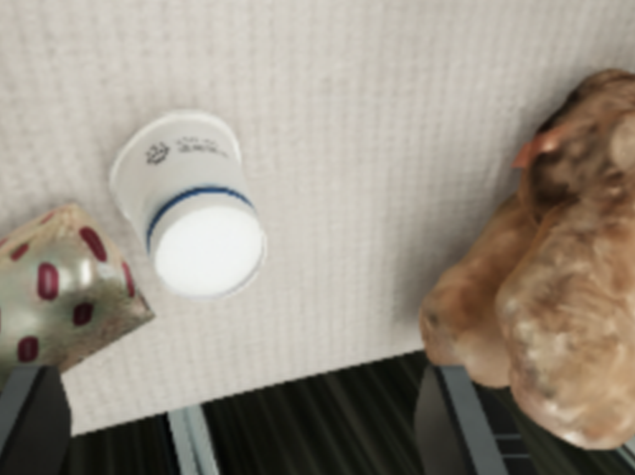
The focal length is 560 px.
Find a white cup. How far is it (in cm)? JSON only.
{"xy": [191, 181], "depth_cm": 25.8}
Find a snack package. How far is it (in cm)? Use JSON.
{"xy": [80, 288], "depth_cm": 29.4}
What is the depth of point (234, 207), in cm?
24.8
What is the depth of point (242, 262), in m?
0.272
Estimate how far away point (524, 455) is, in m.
0.099
